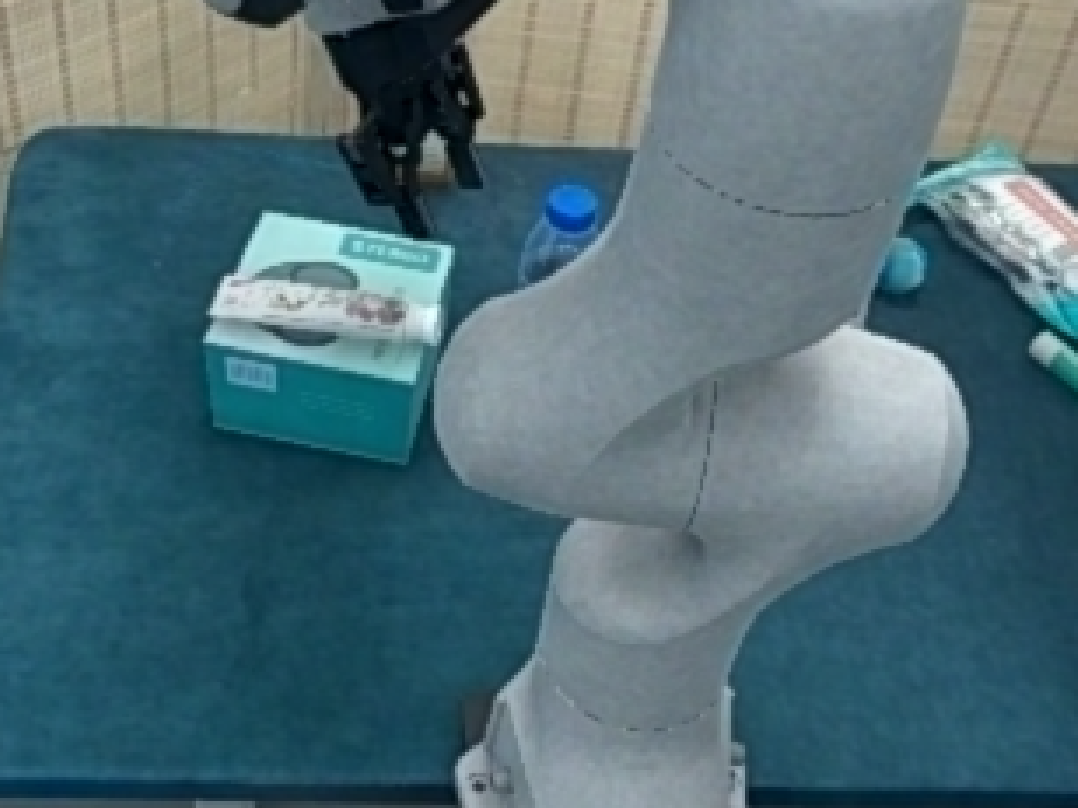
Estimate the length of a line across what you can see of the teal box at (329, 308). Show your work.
True size ≈ 18.5 cm
Edges: (303, 444), (346, 227)
Size in pixels = √((346 - 303)² + (444 - 227)²) = 221 px
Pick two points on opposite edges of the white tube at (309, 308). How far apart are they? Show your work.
True size ≈ 17.6 cm
Edges: (217, 297), (440, 325)
Size in pixels = √((440 - 217)² + (325 - 297)²) = 225 px
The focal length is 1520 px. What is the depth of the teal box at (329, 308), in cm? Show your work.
Depth = focal length × true size / size in pixels = 1520 × 18.5 / 221 = 127.2 cm
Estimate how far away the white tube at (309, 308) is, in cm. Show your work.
Depth = focal length × true size / size in pixels = 1520 × 17.6 / 225 = 118.9 cm
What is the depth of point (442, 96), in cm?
107.0
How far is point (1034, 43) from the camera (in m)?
1.715
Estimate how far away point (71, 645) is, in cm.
105.3
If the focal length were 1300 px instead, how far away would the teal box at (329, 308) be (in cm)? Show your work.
Depth = focal length × true size / size in pixels = 1300 × 18.5 / 221 = 108.8 cm
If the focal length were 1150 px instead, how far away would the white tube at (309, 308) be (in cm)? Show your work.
Depth = focal length × true size / size in pixels = 1150 × 17.6 / 225 = 90.0 cm
